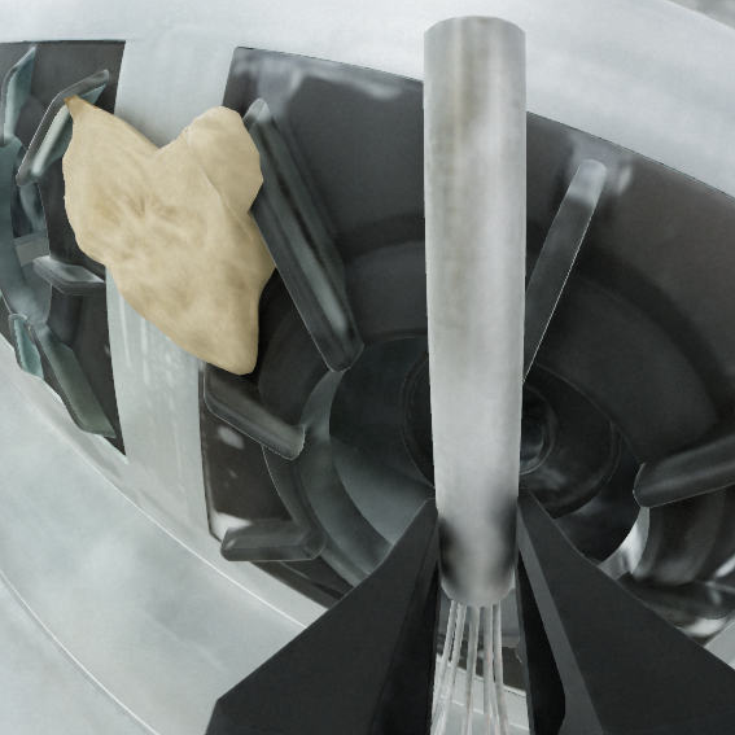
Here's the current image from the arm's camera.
Of the beige cloth at <206, 250> and the steel whisk at <473, 210>, the shallower in depth is the steel whisk.
Checking the spot at <302, 368> against the spot at <371, 280>, the one with less depth is the spot at <371, 280>.
Of the spot at <558, 4> and the spot at <186, 259>, the one nearer the lens is the spot at <558, 4>.
Along the camera's viewing axis, the spot at <245, 550> is 10in out.
